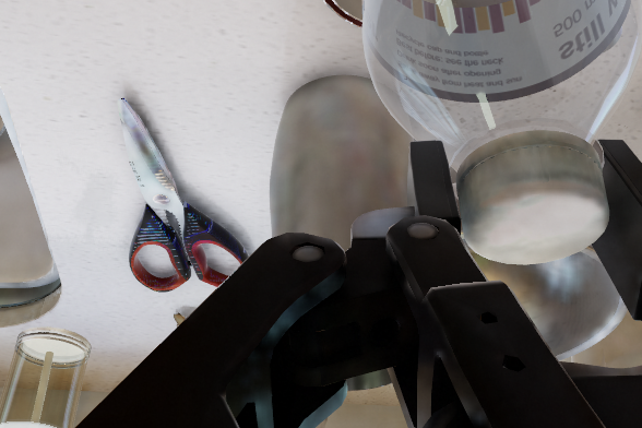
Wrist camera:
Suppose you drive the end effector forward by 5 inches. Would you still come up short of the scissors near (133, 130)? Return a boolean.
True

How should I move, left or right, to get my gripper in line with the scissors near (133, 130)? Reply in plain English.
I'd say left.

